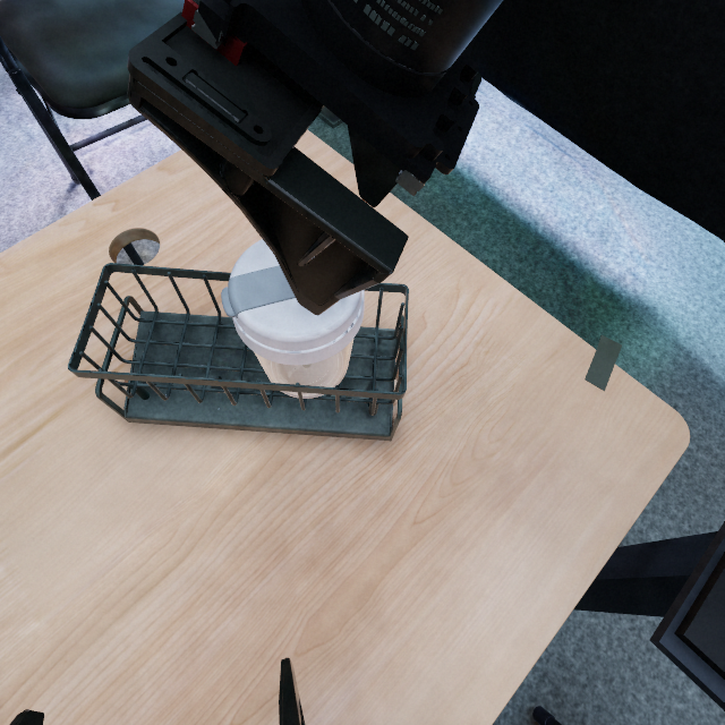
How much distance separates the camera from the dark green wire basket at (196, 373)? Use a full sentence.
The dark green wire basket at (196, 373) lies at roughly 40.3 cm from the camera.

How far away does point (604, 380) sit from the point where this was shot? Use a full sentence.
The estimated depth of point (604, 380) from the camera is 44.3 cm.

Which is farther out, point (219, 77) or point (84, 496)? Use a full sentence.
Out of point (219, 77) and point (84, 496), the one further from the camera is point (84, 496).

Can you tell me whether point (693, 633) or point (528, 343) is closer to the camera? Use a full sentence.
For point (693, 633) versus point (528, 343), closer to the camera is point (693, 633).

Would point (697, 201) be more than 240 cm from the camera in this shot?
Nope.

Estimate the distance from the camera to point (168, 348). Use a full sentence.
The estimated depth of point (168, 348) from the camera is 40.5 cm.

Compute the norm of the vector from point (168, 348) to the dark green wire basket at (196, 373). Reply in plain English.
Straight-line distance, point (168, 348) to the dark green wire basket at (196, 373): 3.3 cm.

